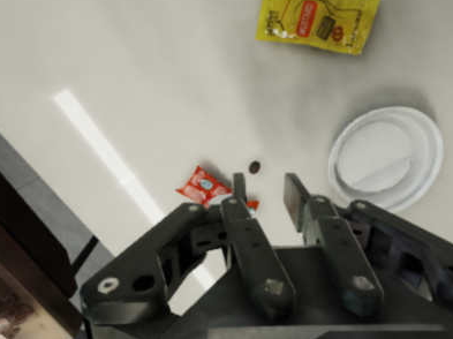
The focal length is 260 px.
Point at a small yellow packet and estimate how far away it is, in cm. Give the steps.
Location: (326, 20)
Endpoints: (261, 8), (370, 27)
Size in pixels = sqrt((370 - 261)^2 + (27 - 8)^2) = 111 px
Actual size ≈ 7.6 cm
Distance from the camera = focal length * actual size / size in pixels = 260 * 7.6 / 111 = 17.8 cm
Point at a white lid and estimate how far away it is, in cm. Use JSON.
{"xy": [369, 159], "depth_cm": 21.9}
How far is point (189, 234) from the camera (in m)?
0.11
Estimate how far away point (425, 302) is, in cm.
7.6
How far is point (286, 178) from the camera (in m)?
0.17
